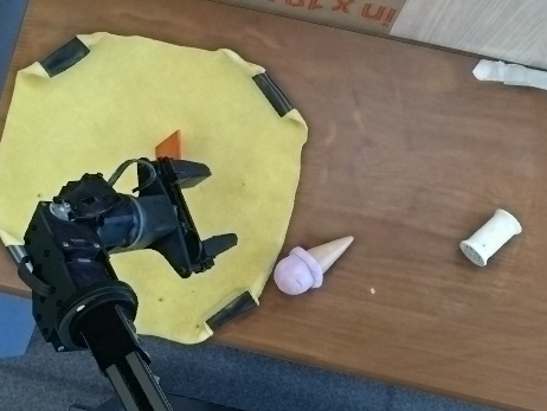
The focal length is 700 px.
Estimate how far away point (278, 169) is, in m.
0.693
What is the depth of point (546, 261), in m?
0.680
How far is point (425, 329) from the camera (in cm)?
66.8
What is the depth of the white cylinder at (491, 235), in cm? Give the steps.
True span ~ 5.7 cm
Edges: (468, 258), (512, 216)
Span in the image = sqrt((512 - 468)**2 + (258 - 216)**2) = 61 px
Distance = focal length * true span / span in the image = 700 * 5.7 / 61 = 65.4 cm
